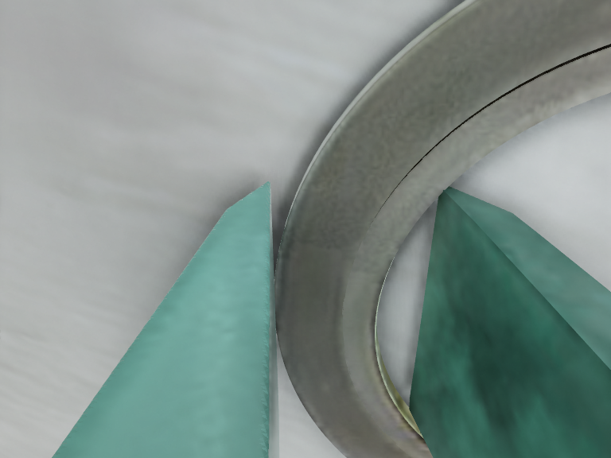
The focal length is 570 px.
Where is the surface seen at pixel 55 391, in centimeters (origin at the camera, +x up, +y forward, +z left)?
(-2.9, 10.2, 4.5)

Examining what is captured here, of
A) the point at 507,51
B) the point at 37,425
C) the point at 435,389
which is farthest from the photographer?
the point at 37,425

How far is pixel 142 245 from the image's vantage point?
0.268 feet

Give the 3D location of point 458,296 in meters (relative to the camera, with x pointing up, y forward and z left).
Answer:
(-0.008, 0.068, -0.018)

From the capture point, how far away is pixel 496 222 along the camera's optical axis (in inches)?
2.42

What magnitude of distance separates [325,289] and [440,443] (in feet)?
0.089

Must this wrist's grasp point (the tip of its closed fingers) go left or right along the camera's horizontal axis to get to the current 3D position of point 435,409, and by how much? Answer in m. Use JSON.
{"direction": "right", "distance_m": 0.018}

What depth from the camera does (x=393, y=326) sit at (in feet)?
0.283

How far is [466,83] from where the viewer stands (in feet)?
0.198

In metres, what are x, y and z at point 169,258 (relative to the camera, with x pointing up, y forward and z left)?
(-0.004, 0.082, 0.020)

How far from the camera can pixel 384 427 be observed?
93 millimetres

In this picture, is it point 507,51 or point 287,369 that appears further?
point 287,369

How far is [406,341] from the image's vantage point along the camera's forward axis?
88mm

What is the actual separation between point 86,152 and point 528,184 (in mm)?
56

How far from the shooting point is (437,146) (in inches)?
2.54

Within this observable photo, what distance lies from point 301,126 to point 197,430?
41 millimetres

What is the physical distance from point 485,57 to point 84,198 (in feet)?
0.177

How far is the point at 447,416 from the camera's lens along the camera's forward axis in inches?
3.00

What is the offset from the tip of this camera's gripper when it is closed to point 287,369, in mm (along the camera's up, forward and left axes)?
(-10, 5, 3)

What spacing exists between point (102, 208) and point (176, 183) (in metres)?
0.012

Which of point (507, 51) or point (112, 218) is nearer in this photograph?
point (507, 51)

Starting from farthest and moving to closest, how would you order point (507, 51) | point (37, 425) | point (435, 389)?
point (37, 425) > point (435, 389) > point (507, 51)

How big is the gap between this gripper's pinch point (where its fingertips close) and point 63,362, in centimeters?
4.5

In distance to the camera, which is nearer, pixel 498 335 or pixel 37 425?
pixel 498 335

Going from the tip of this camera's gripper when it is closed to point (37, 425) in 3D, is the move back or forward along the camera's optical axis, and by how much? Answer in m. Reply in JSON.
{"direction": "forward", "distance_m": 0.024}

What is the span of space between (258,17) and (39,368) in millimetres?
72

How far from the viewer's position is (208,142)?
0.235ft
